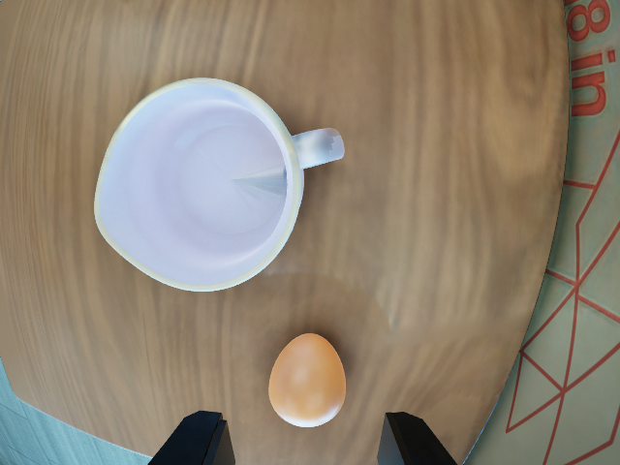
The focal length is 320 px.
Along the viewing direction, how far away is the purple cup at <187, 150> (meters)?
about 0.115 m
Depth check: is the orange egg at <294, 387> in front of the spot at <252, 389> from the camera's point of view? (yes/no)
yes
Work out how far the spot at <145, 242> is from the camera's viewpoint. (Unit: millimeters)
about 87 mm
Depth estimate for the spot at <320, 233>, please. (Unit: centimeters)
about 12.5 cm
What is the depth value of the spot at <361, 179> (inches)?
about 4.7 in
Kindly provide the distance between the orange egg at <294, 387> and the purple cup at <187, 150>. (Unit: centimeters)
about 9.7 cm
